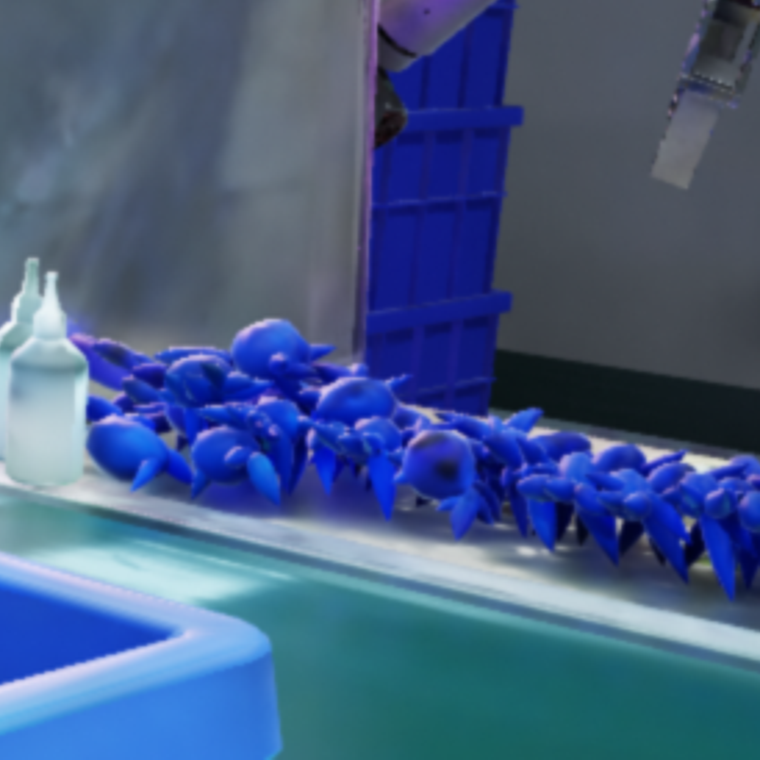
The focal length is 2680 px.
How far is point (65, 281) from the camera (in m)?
1.40
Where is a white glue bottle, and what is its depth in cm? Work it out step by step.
Location: (37, 373)
Edge pixels: (43, 484), (49, 341)
Apparent size = √((49 − 43)² + (484 − 341)²) = 143 px
Real size ≈ 6.7 cm
Depth = focal length × real size / apparent size = 2680 × 6.7 / 143 = 125.6 cm
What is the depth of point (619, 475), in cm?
115.0
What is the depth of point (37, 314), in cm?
125.6
